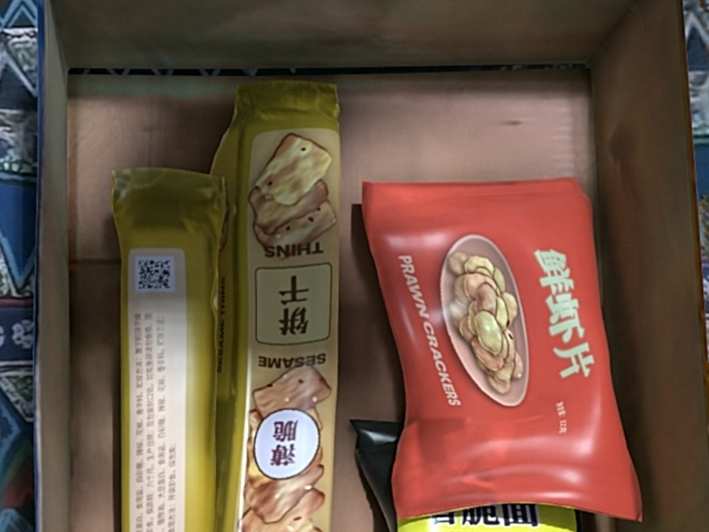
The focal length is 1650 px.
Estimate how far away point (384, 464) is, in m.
0.661
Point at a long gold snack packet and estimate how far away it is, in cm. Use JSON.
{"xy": [175, 258], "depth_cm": 64.0}
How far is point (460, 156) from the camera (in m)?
0.702
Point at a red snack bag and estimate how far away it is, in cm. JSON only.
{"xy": [512, 249], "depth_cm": 65.8}
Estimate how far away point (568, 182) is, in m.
0.692
